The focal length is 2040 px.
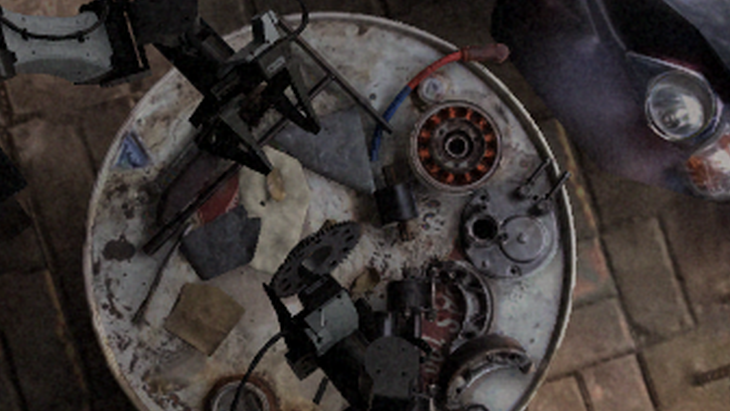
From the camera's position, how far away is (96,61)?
2090mm

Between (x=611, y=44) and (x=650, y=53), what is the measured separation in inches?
2.21

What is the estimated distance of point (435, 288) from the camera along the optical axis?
2.315 m

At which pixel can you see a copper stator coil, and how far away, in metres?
(457, 162), 2.364 metres

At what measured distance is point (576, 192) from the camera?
10.675 feet

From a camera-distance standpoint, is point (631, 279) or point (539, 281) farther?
point (631, 279)

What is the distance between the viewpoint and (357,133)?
7.777 ft

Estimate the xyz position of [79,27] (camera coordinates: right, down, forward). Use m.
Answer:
(-0.288, -0.180, 2.079)

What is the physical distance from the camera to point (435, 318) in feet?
7.579

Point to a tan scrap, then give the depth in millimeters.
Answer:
(211,307), 2333 millimeters

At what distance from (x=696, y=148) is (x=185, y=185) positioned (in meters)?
0.909

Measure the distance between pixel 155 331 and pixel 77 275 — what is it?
35.09 inches

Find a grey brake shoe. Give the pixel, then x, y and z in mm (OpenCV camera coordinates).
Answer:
(472,294), at (124, 103, 2347)

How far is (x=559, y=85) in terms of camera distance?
9.453ft

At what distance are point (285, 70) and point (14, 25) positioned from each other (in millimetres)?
320

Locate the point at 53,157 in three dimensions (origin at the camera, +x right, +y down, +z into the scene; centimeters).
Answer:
(-48.6, -7.4, 321.0)

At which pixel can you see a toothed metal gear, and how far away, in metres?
(344, 238), 2.201 metres

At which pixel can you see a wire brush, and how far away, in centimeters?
(194, 183), 234.0 centimeters

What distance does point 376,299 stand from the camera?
2353 millimetres

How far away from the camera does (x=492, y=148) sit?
93.25 inches

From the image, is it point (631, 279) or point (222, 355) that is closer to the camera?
point (222, 355)
